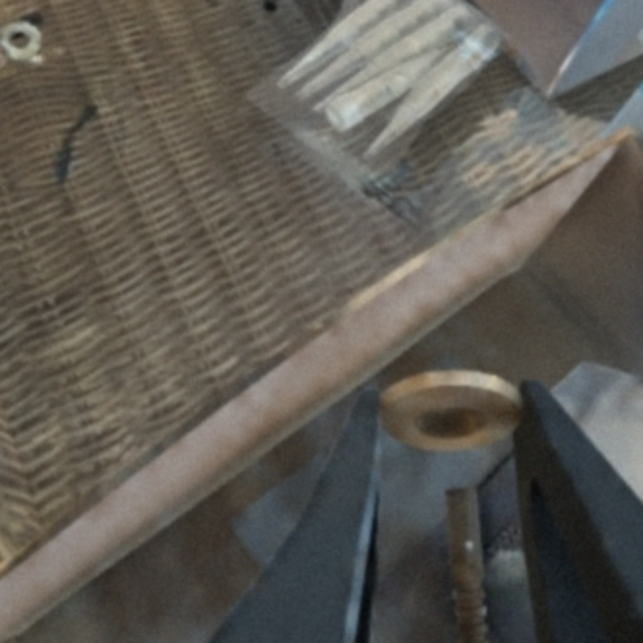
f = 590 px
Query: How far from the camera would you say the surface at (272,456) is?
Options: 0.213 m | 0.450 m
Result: 0.213 m
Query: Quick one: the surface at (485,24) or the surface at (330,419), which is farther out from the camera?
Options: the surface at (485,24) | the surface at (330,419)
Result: the surface at (485,24)
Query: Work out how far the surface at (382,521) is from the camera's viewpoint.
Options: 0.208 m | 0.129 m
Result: 0.208 m
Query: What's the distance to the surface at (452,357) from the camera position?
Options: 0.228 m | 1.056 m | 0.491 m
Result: 0.228 m
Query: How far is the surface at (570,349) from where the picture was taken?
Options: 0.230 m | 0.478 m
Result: 0.230 m
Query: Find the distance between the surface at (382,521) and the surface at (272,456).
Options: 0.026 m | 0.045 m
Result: 0.045 m
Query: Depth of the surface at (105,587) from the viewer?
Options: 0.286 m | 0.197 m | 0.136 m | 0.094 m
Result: 0.197 m
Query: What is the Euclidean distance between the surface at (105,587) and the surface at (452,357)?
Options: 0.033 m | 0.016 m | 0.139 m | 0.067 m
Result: 0.139 m
